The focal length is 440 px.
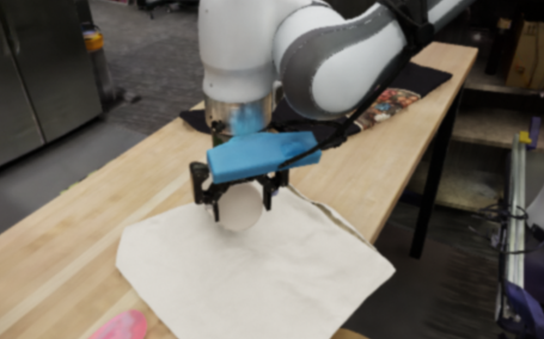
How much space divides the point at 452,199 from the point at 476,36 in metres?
0.80

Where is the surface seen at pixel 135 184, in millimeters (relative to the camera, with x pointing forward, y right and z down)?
(919, -288, 31)

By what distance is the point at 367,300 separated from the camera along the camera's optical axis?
185.9cm

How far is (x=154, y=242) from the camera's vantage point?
0.77 meters

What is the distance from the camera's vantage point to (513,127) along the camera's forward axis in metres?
2.10

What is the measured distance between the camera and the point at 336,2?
6.215ft

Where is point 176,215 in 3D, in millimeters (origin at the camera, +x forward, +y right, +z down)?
(809, -177, 85)

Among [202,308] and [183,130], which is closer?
[202,308]

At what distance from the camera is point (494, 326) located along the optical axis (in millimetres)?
1753

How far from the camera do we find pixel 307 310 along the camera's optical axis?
64.7cm

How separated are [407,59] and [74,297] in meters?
0.59

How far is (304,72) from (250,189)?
0.992 ft

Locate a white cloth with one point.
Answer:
(283,299)

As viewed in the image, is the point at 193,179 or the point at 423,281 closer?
the point at 193,179

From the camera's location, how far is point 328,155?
3.257 feet

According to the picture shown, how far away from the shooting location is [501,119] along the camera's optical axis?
7.091 ft

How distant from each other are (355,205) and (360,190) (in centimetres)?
5.1

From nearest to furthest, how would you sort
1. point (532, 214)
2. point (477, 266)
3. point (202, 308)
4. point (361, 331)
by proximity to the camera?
point (202, 308) → point (532, 214) → point (361, 331) → point (477, 266)
